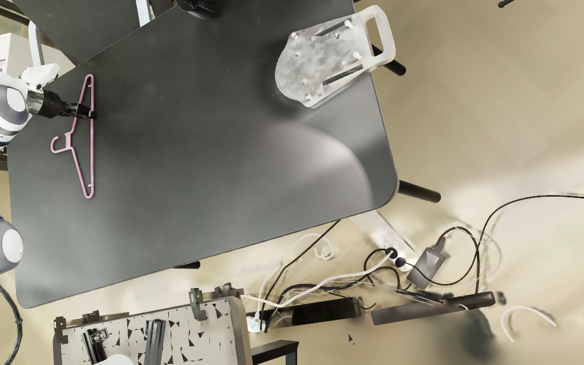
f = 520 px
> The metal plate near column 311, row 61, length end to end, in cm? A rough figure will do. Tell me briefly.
29 cm.
